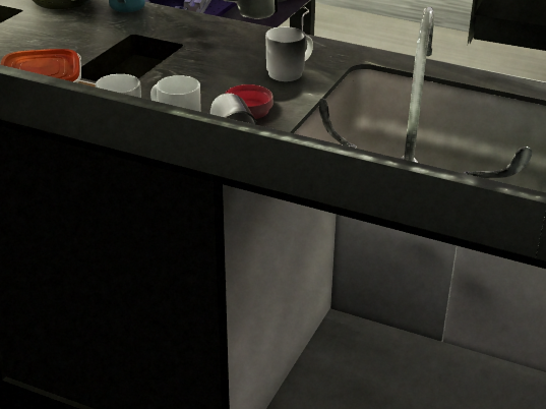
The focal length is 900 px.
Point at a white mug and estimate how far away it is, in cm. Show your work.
Position in the image: (294, 56)
Edges: (289, 27), (289, 81)
Size in pixels = 81 - 27 = 54 px
Physical size ≈ 11.5 cm
Depth = focal length * physical size / size in pixels = 900 * 11.5 / 54 = 191.7 cm
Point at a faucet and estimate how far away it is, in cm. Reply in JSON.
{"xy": [415, 97], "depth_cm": 141.7}
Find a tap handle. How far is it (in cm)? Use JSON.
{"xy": [517, 167], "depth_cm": 146.1}
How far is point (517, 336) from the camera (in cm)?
224.4
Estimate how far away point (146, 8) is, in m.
2.157
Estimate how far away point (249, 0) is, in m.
1.384
